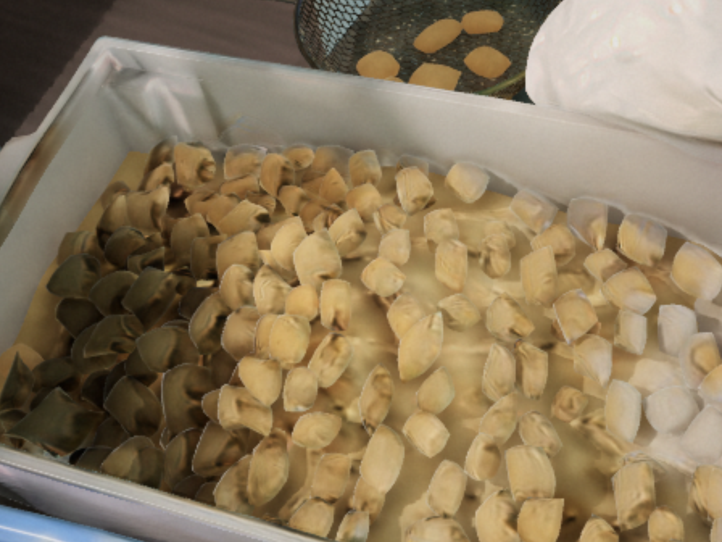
The 3D distance between the tan pillow-shaped food near 410,200 and the point at 289,349 comes to 13.7 centimeters.
The estimated depth of the tan pillow-shaped food near 410,200 from the camera is 77.3 centimeters.
The photo places the point at 447,416 at a depth of 69.8 centimeters.
